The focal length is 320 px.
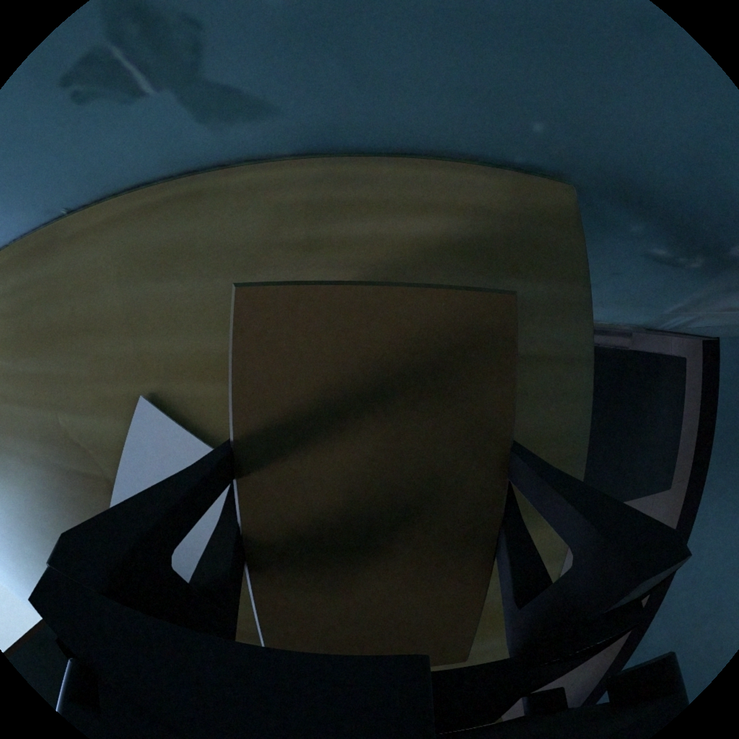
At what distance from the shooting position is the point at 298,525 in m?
0.09

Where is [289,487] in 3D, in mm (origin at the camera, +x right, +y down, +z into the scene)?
(-23, 34, 86)

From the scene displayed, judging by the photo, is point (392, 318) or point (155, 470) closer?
point (392, 318)

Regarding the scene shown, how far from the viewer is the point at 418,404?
8.6cm

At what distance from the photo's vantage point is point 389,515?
8.7cm

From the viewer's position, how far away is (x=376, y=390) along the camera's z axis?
0.282ft

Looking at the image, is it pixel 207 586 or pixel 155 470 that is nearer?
pixel 207 586

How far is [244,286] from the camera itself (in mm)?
85

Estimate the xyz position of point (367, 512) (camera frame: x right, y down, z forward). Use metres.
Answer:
(-0.001, 0.042, 0.087)

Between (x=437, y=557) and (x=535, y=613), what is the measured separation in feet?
0.12

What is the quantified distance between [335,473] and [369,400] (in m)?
0.02

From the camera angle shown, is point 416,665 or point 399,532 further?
point 399,532

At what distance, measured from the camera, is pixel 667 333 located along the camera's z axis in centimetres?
83.2

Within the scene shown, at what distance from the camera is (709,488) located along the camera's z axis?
32.20 inches

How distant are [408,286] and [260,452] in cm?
6.3

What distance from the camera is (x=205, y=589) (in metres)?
0.07

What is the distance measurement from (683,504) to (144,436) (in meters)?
2.04
